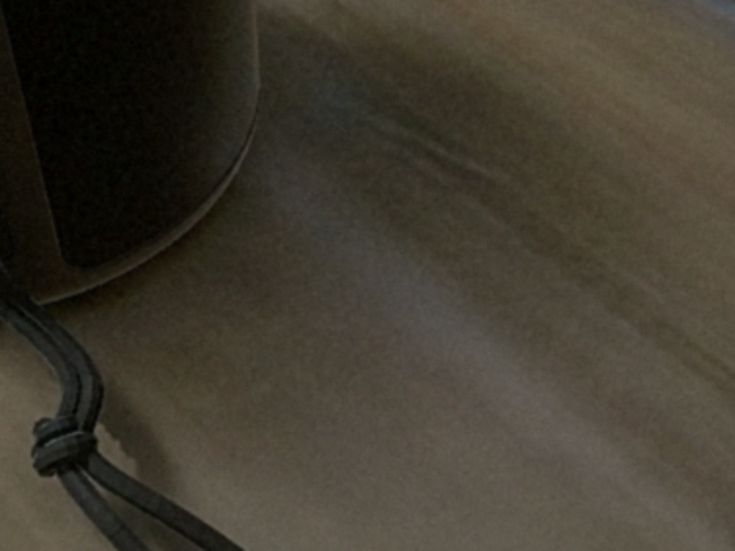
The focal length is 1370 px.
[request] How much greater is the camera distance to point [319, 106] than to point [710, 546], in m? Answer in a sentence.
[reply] Point [319, 106] is farther by 0.046 metres.
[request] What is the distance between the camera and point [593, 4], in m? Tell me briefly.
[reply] 0.231 metres.
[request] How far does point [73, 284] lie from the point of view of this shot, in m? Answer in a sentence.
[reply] The depth is 0.185 metres.
